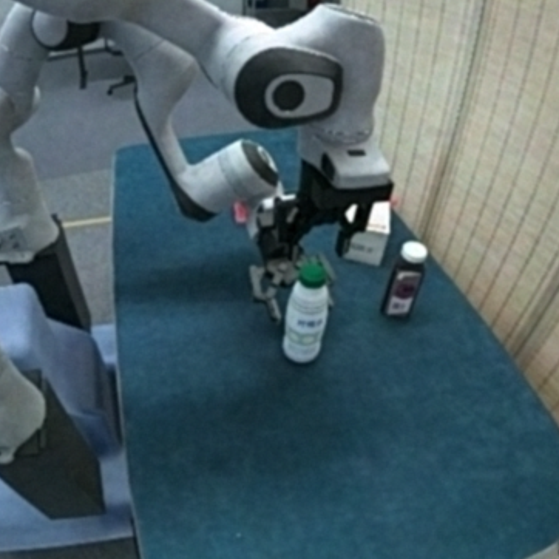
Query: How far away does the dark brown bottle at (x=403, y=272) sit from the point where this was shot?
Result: 76.8 centimeters
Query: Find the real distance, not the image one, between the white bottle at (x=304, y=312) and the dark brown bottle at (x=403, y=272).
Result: 22.2 centimeters
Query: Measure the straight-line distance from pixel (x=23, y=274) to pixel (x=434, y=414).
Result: 95.3 centimeters
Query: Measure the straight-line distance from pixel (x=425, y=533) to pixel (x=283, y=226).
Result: 48.7 centimeters
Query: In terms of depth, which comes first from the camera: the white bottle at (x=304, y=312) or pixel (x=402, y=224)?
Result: the white bottle at (x=304, y=312)
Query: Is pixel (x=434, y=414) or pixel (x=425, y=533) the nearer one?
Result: pixel (x=425, y=533)
